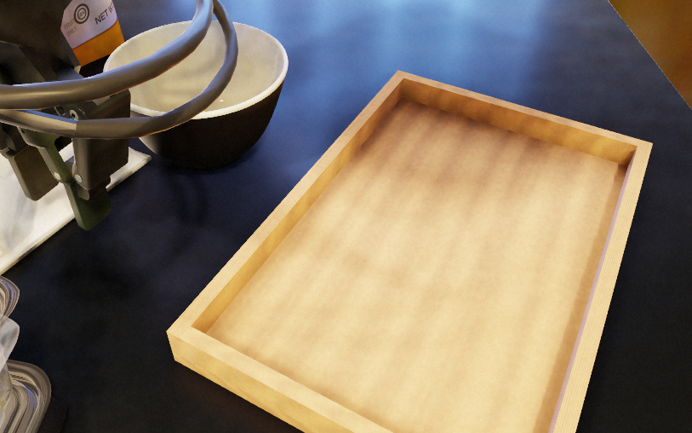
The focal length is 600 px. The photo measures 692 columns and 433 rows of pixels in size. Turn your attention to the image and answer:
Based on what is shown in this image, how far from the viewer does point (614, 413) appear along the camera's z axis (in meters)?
0.292

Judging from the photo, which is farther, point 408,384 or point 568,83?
point 568,83

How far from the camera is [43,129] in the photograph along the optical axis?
14.8 centimetres

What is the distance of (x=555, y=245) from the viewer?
0.357m

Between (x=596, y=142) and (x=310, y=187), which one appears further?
(x=596, y=142)

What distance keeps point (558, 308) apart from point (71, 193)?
27.0cm

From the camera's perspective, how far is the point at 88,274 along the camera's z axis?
0.337 metres

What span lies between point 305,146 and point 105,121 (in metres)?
0.274

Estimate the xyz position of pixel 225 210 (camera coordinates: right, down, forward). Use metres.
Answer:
(-0.076, -0.004, 0.378)

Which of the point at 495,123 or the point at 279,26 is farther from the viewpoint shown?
the point at 279,26

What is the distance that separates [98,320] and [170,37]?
20.2 centimetres

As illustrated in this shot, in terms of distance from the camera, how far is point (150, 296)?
328mm

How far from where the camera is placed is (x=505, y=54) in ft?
1.727

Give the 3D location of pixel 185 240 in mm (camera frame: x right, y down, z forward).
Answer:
(-97, 15, 358)

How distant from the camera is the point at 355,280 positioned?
0.332m

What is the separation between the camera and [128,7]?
57.1cm

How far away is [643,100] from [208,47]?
33.7 centimetres
